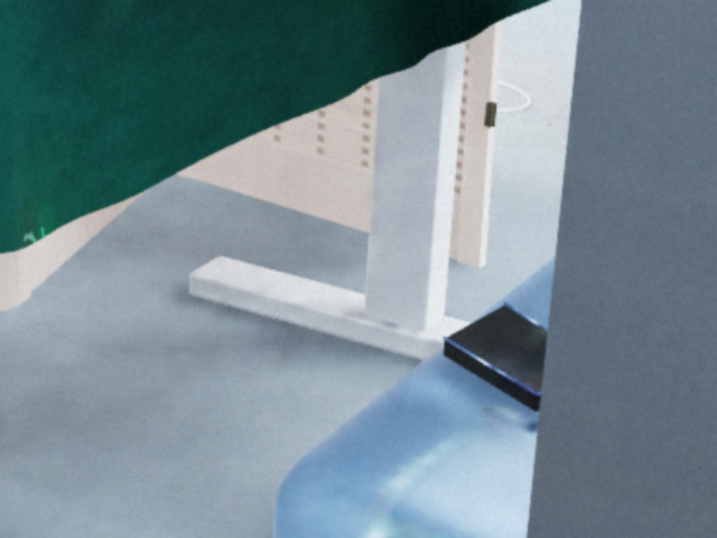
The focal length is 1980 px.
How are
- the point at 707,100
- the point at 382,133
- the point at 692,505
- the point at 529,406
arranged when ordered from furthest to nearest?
the point at 382,133, the point at 529,406, the point at 692,505, the point at 707,100

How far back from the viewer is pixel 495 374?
59.24 inches

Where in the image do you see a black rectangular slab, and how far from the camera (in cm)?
(492,347), 153.7 cm

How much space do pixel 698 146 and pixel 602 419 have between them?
195mm

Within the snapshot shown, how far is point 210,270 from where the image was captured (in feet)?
7.738

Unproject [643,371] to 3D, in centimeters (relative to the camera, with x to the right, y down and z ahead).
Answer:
(17.6, 6.4, 123.0)

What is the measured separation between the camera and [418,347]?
2.227m

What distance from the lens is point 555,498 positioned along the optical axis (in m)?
1.293

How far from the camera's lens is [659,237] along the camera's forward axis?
3.921 ft

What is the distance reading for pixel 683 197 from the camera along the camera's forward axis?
3.867ft

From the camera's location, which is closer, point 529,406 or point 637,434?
point 637,434

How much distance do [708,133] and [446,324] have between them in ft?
3.645

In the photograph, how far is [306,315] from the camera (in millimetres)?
2286

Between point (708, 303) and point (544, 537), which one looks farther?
point (544, 537)

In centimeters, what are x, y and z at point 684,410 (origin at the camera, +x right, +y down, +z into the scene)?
(20.0, 8.7, 122.3)

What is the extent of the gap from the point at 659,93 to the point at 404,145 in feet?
3.297

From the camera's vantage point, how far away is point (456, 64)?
213.1cm
